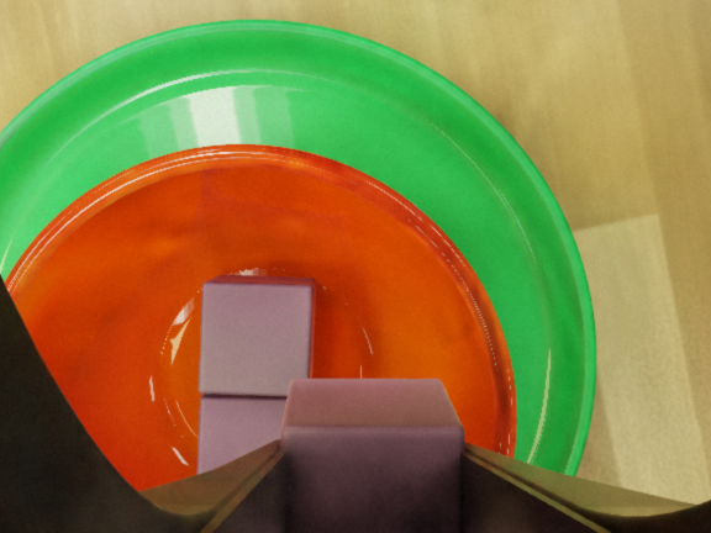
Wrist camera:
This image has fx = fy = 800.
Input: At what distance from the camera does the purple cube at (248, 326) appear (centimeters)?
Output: 18.2
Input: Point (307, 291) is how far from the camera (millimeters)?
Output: 182
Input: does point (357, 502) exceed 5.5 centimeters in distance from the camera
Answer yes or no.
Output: Yes
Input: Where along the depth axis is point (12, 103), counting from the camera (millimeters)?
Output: 241
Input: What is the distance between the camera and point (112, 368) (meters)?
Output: 0.198
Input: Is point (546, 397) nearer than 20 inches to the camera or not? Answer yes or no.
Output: Yes
